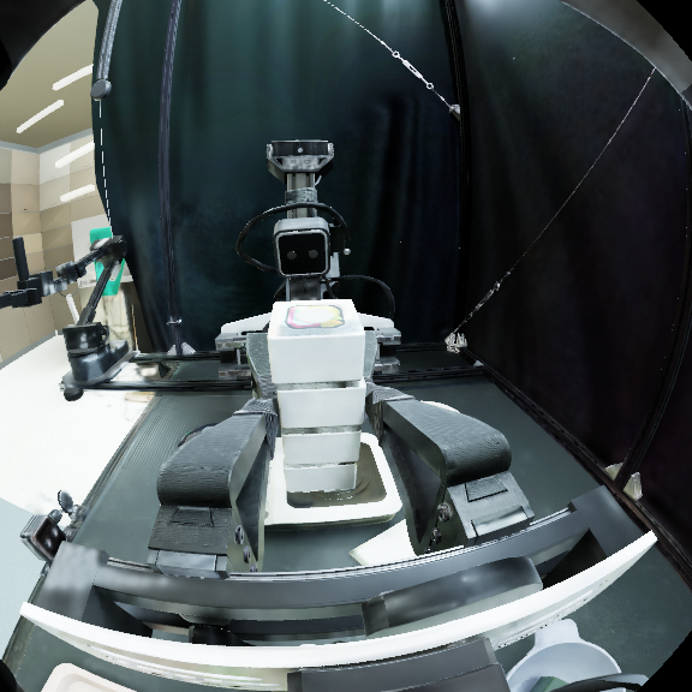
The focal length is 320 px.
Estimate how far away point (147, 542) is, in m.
0.29
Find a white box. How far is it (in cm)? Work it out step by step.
Position in the image: (338, 478)
Opposite edges: (284, 475), (354, 478)
Apparent size = sqrt((354 - 284)^2 + (478 - 475)^2) = 70 px
Real size: about 3.6 cm
Distance = focal length * real size / apparent size = 320 * 3.6 / 70 = 16.5 cm
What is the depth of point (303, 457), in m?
0.15
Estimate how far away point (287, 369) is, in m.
0.13
